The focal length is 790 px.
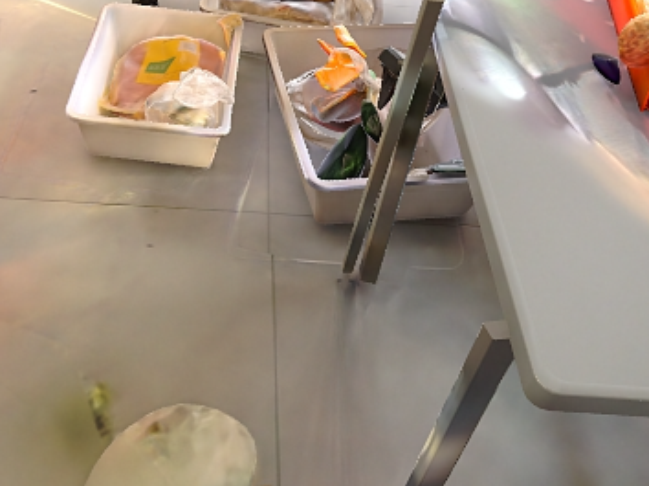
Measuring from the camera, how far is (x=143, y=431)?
3.790 ft

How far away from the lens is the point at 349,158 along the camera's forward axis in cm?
151.1

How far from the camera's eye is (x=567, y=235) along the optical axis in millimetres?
826

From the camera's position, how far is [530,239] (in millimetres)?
815

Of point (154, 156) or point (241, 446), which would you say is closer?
point (241, 446)

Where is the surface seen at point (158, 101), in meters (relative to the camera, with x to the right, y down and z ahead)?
(-0.336, -0.286, 1.570)

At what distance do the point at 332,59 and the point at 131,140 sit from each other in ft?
1.385

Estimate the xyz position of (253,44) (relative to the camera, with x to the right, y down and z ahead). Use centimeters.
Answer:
(-16.7, -47.1, 185.6)

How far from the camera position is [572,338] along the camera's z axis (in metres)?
0.739

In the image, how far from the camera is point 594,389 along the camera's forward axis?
2.312ft

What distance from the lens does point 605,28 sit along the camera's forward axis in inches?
43.85

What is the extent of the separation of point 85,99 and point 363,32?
0.630m

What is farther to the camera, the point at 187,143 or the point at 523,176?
the point at 187,143

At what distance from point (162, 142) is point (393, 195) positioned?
0.498m

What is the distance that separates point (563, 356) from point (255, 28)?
1290mm

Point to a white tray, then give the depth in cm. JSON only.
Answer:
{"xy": [123, 138], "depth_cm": 152.0}

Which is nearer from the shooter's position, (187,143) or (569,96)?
(569,96)

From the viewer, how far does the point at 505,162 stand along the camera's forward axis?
2.925ft
